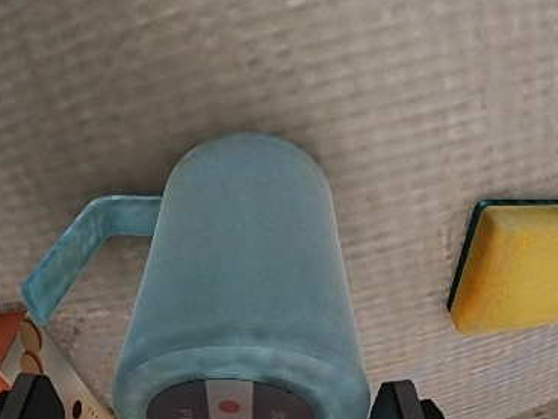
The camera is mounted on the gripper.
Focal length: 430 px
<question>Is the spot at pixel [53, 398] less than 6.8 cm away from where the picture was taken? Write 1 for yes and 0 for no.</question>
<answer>0</answer>
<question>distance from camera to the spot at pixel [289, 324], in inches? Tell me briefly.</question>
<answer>The estimated depth of the spot at pixel [289, 324] from the camera is 3.6 in.</answer>
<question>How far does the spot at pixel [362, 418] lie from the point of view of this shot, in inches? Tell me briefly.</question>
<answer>The spot at pixel [362, 418] appears at a camera distance of 4.0 in.</answer>
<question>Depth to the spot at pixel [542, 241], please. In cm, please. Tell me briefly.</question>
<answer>Along the camera's viewing axis, the spot at pixel [542, 241] is 17.7 cm out.</answer>
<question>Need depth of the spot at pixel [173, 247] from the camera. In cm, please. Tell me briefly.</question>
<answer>From the viewpoint of this photo, the spot at pixel [173, 247] is 12.0 cm away.</answer>
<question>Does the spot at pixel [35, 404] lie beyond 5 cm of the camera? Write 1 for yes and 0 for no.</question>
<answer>1</answer>
